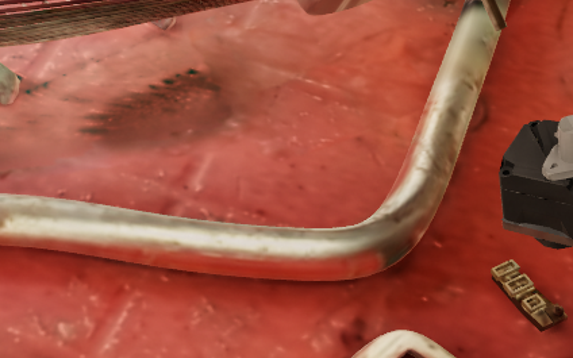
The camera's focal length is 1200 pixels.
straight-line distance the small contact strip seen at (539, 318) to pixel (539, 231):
19.4 centimeters
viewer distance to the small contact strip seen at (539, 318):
52.2 centimeters
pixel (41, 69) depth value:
61.3 centimeters
